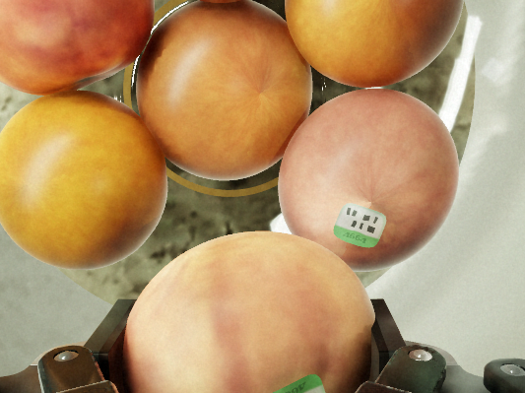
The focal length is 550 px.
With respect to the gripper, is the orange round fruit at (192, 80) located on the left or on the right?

left

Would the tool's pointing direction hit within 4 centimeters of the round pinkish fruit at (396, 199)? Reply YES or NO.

NO

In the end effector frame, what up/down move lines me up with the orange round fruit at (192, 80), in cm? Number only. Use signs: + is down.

-7.5

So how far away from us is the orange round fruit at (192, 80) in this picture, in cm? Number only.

18.3

